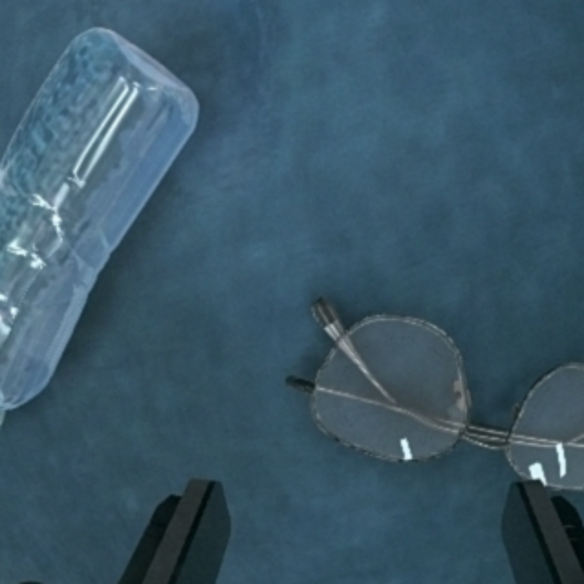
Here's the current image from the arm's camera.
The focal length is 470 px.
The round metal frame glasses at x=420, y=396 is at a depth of 14.8 cm.
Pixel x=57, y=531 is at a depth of 20.1 cm.
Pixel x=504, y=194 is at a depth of 15.5 cm.
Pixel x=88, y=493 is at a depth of 19.5 cm.
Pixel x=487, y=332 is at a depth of 16.1 cm.
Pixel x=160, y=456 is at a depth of 18.6 cm.
